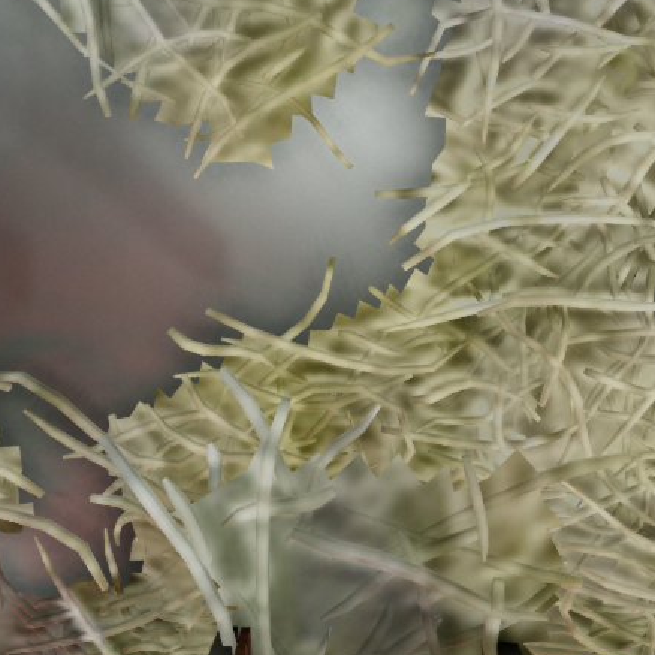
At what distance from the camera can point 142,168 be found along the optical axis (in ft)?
0.602

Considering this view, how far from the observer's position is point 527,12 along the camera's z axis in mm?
156

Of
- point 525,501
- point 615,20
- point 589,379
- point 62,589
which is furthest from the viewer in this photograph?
point 62,589

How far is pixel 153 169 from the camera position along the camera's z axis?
0.183 meters

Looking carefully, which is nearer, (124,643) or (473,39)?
(473,39)

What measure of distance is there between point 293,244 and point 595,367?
10.7cm

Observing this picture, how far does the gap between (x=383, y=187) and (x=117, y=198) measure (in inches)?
3.22

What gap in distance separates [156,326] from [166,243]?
2.8cm

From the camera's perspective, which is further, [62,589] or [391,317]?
[62,589]

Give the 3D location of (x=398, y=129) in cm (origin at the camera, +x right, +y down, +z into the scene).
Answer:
(2.2, -6.0, 17.7)

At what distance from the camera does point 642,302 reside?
0.181 meters

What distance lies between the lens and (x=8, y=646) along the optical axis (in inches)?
9.40

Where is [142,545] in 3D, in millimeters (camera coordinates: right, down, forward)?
(-63, 74, 217)

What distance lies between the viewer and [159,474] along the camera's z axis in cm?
20.9

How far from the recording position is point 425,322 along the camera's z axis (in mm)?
178

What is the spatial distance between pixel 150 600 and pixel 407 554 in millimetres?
138

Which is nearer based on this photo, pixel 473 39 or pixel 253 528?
pixel 253 528

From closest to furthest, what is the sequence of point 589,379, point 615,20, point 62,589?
point 615,20 → point 589,379 → point 62,589

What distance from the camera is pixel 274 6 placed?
0.155 meters

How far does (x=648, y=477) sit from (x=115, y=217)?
0.195 metres

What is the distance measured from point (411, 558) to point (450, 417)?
7.3 centimetres

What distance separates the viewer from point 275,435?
11.9 cm

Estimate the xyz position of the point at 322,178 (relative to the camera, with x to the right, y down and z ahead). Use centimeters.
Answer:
(-0.1, -4.6, 18.3)
